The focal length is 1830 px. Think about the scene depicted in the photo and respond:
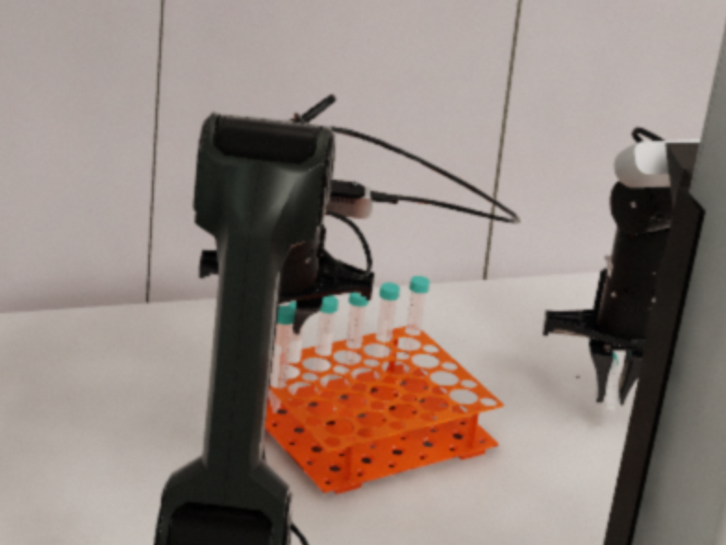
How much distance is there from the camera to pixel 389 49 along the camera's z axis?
79.73 inches

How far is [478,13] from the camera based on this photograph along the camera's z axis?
2037mm

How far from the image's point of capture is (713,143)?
1.105 meters

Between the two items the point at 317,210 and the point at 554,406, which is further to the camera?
the point at 554,406

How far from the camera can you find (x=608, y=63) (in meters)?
2.112

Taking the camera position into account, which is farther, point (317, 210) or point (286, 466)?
point (286, 466)

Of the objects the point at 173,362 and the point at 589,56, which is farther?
the point at 589,56

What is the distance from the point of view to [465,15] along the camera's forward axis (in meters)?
2.033

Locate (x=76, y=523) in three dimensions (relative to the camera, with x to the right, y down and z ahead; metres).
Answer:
(-0.264, 0.232, 1.698)

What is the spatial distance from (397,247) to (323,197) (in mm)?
810

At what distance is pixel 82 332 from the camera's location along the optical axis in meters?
1.991

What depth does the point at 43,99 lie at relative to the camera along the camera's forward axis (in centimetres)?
193.4

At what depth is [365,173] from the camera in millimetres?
2087

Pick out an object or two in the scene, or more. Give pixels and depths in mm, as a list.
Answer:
- orange test tube rack (347, 418): 1877 mm

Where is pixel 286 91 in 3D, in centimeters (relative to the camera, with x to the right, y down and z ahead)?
(-8.4, -19.7, 201.3)

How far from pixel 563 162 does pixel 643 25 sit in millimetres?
183

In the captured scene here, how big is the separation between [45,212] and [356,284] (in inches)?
17.12

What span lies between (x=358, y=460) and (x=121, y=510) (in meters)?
0.243
